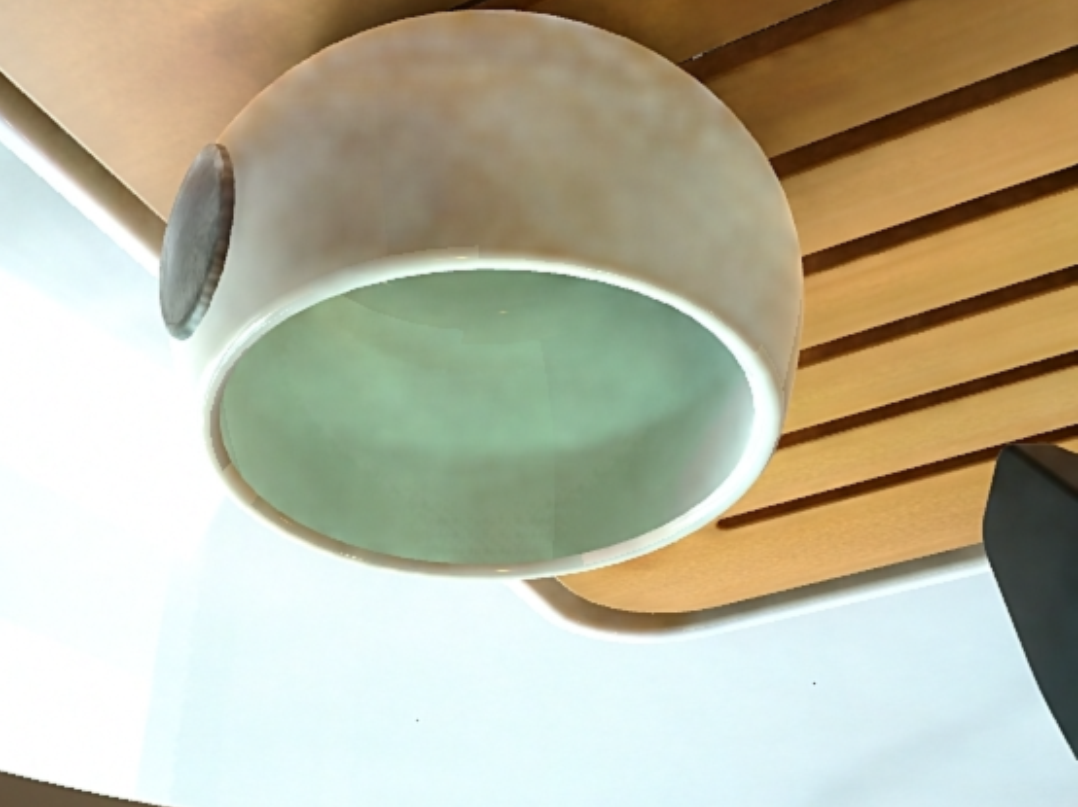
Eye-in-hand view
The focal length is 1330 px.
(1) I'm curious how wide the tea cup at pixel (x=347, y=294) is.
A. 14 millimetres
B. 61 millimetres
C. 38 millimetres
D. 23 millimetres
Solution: B
